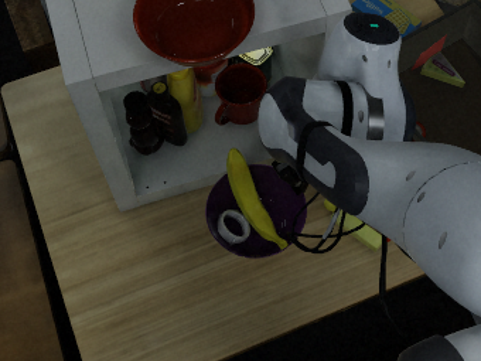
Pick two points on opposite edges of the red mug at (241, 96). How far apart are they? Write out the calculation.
Physical size: about 11.4 cm
Opposite edges: (241, 62), (241, 124)
Size in the image = 124 - 62 = 62 px
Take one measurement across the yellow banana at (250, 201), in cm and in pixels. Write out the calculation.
Physical size: about 15.2 cm
Opposite edges: (227, 155), (271, 240)
Size in the image = sqrt((271 - 227)^2 + (240 - 155)^2) = 96 px
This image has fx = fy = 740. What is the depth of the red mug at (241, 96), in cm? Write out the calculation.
Depth = focal length * physical size / size in the image = 740 * 11.4 / 62 = 136.1 cm
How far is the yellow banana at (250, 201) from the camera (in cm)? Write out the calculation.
Depth = focal length * physical size / size in the image = 740 * 15.2 / 96 = 117.2 cm
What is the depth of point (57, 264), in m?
1.309
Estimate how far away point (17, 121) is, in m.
1.450
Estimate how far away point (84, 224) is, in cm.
134.4
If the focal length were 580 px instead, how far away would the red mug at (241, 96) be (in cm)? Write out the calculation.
Depth = focal length * physical size / size in the image = 580 * 11.4 / 62 = 106.6 cm
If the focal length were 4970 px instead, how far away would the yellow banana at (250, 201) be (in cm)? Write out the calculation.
Depth = focal length * physical size / size in the image = 4970 * 15.2 / 96 = 786.9 cm
